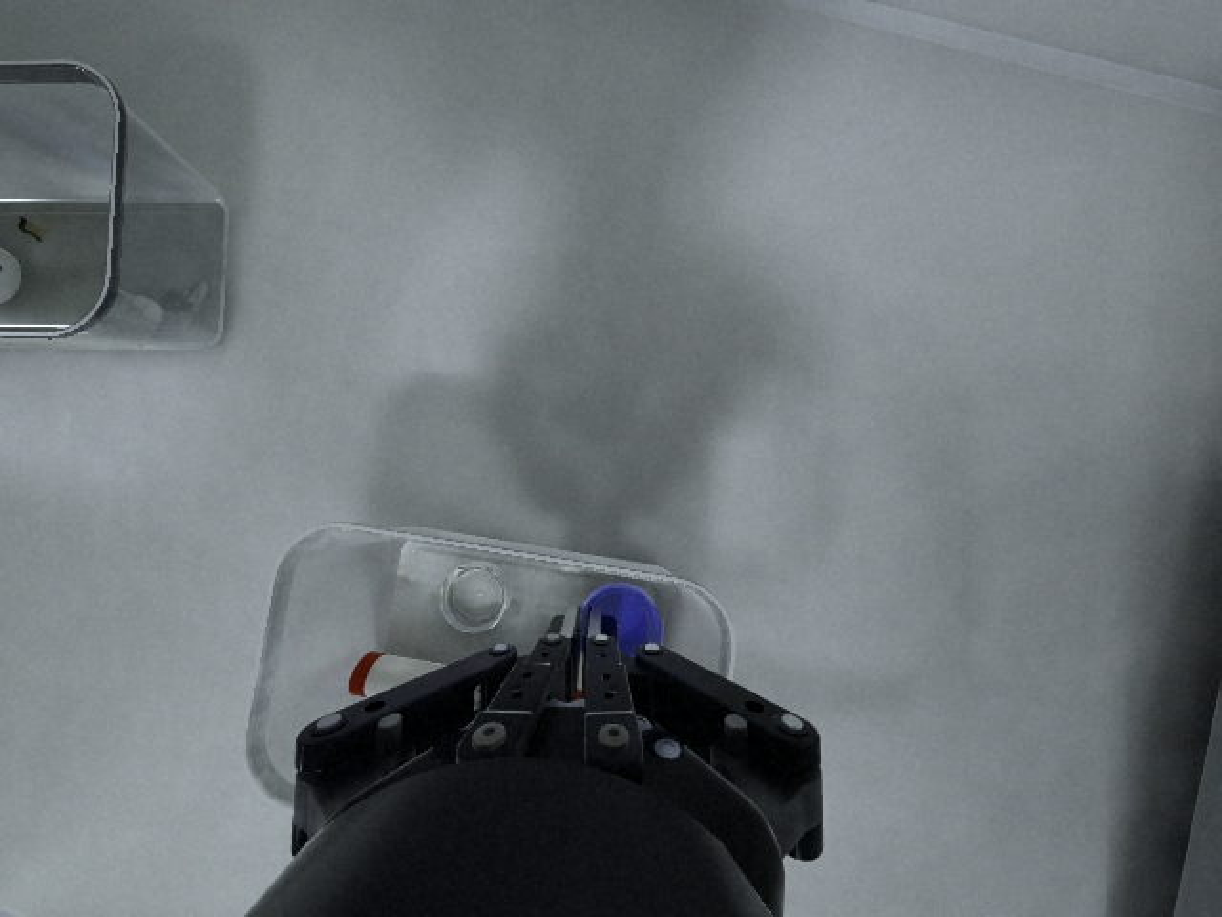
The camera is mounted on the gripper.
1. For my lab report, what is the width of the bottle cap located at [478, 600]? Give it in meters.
0.035 meters
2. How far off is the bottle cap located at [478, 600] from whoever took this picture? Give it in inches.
7.1 inches
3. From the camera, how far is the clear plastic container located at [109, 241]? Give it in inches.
5.4 inches
